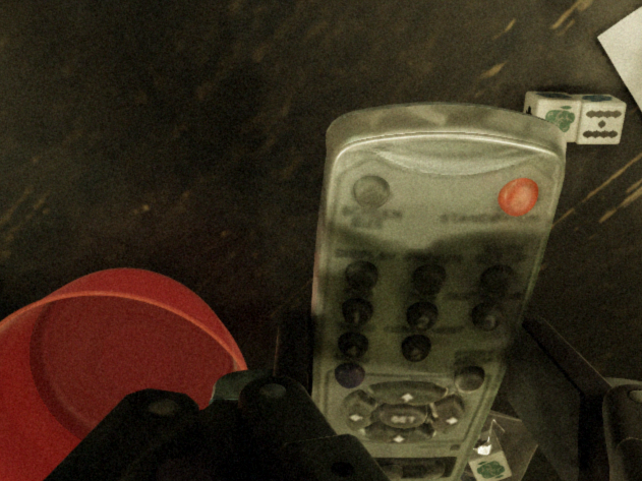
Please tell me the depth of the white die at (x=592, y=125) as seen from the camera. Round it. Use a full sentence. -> The white die at (x=592, y=125) appears at a camera distance of 0.26 metres.
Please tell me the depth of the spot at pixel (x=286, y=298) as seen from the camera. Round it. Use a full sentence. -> The spot at pixel (x=286, y=298) appears at a camera distance of 0.30 metres.
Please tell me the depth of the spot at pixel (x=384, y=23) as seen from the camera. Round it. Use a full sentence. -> The spot at pixel (x=384, y=23) appears at a camera distance of 0.26 metres.
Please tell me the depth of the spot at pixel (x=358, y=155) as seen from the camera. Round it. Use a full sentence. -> The spot at pixel (x=358, y=155) appears at a camera distance of 0.13 metres.
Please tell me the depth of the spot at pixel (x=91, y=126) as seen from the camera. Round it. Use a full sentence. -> The spot at pixel (x=91, y=126) appears at a camera distance of 0.27 metres.
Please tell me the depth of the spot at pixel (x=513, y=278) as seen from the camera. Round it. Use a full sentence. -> The spot at pixel (x=513, y=278) appears at a camera distance of 0.15 metres.
